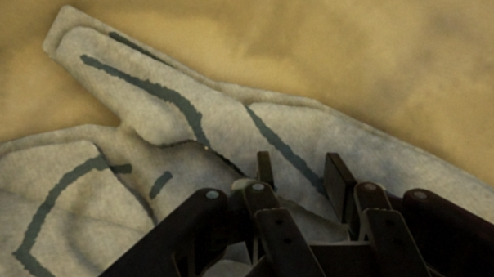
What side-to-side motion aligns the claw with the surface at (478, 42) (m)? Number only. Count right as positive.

0.149

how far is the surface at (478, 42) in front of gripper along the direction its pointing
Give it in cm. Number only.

7.7

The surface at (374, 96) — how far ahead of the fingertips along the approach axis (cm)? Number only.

5.7

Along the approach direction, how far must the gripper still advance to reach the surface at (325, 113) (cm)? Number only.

4.2

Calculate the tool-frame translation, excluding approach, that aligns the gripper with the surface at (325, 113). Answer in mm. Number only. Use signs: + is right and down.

26, -19

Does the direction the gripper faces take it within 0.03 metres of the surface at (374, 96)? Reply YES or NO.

NO.

